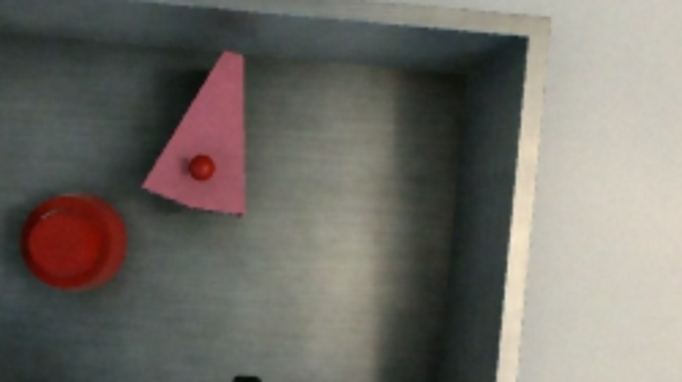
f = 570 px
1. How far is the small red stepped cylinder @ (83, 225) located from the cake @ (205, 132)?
about 4.6 cm
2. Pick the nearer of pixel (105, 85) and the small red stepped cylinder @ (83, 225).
the small red stepped cylinder @ (83, 225)
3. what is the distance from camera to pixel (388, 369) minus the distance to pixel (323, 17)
about 3.5 cm
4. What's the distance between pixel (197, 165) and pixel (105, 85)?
about 5.5 cm
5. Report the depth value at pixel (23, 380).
about 17.2 cm
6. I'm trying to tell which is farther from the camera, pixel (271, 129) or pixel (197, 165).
pixel (271, 129)
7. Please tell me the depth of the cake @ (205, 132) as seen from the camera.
about 16.8 cm
